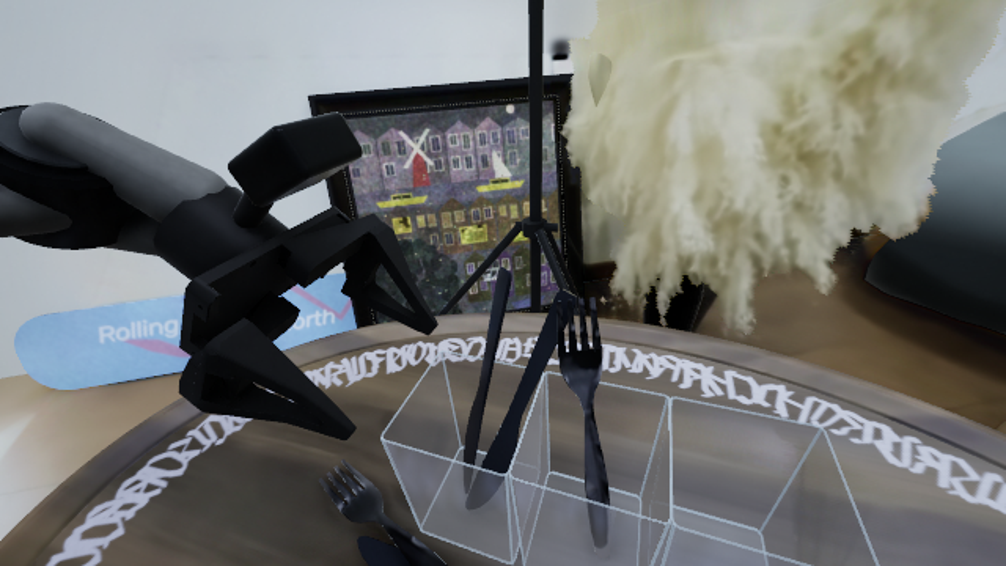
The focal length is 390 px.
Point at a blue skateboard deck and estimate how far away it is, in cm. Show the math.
Pixel: (73, 345)
Opposite edges: (96, 306), (107, 383)
Span in pixels = √((107 - 96)² + (383 - 306)²) = 78 px
Real span ≈ 19.7 cm
Distance = focal length × real span / span in pixels = 390 × 19.7 / 78 = 98.5 cm
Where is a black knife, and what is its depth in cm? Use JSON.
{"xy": [528, 382], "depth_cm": 24.4}
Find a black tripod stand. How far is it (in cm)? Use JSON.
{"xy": [560, 274], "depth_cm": 66.3}
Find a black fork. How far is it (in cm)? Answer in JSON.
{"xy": [585, 368], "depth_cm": 23.3}
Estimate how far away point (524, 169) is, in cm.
95.2
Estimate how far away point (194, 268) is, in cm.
20.8
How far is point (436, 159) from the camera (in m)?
0.918
